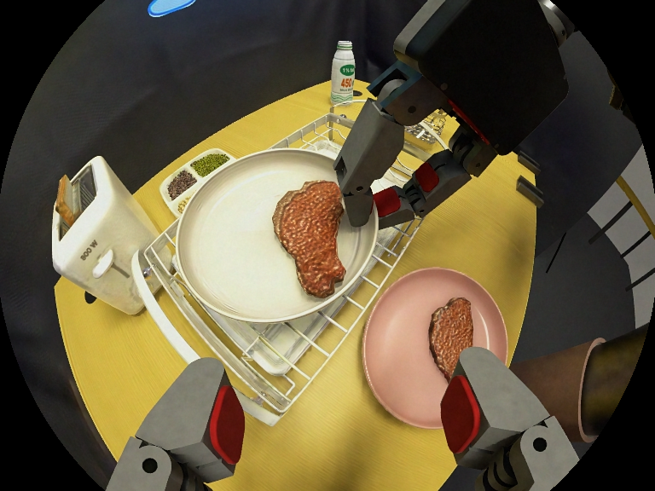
Operator: Of the white dish rack located at (188, 355) and the spot at pixel (428, 191), which one is farther from the camera?
[A] the spot at pixel (428, 191)
[B] the white dish rack located at (188, 355)
Robot: [A] the spot at pixel (428, 191)
Operator: Of the spot at pixel (314, 333) and the red steak located at (316, 266), which one is farther from the camera?
[A] the red steak located at (316, 266)
[B] the spot at pixel (314, 333)
Robot: [B] the spot at pixel (314, 333)
Operator: Of the spot at pixel (484, 91) and the spot at pixel (96, 288), which one is farther from the camera?
[A] the spot at pixel (484, 91)
[B] the spot at pixel (96, 288)
Robot: [B] the spot at pixel (96, 288)
Operator: Of the spot at pixel (476, 85) and the spot at pixel (312, 229), which one is farther from the camera?
[A] the spot at pixel (476, 85)
[B] the spot at pixel (312, 229)
Robot: [B] the spot at pixel (312, 229)
Operator: From where this photo was taken, how far away is the spot at pixel (489, 65)?
[A] 1.2 centimeters
[B] 4.5 centimeters
[C] 8.6 centimeters
[D] 2.3 centimeters
Robot: [C] 8.6 centimeters
Operator: Can you estimate how far the white dish rack located at (188, 355) is from the red steak located at (316, 266)?
[A] 7.9 centimeters
[B] 13.1 centimeters
Robot: [B] 13.1 centimeters
Operator: I need the actual distance from the spot at pixel (314, 333) to the spot at pixel (428, 191), not the on-screen one.
[A] 19.7 centimeters
[B] 10.2 centimeters
[C] 5.3 centimeters
[D] 37.8 centimeters
Robot: [A] 19.7 centimeters
